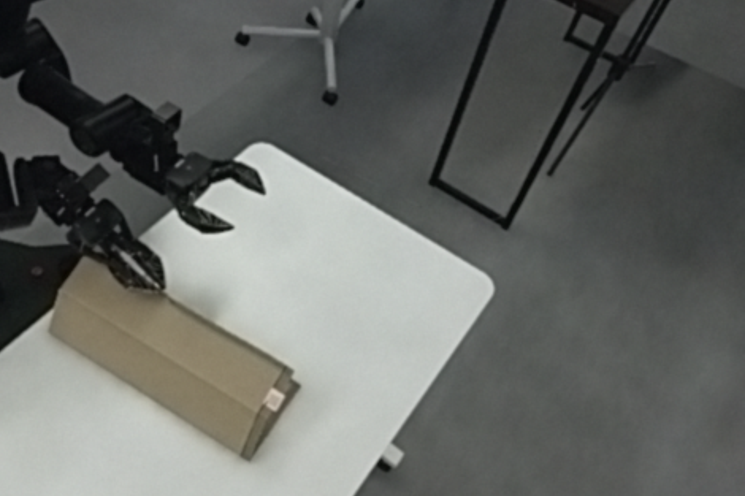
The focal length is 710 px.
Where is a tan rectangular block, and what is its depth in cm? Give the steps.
Pixel: (202, 355)
Endpoints: (65, 283), (277, 420)
Span in the image = sqrt((277 - 65)^2 + (420 - 283)^2) = 252 px
True span: about 41.9 cm
Depth = focal length * true span / span in the image = 710 * 41.9 / 252 = 118.1 cm
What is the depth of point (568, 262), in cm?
247.6
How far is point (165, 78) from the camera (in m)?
2.894
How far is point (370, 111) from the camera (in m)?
2.885
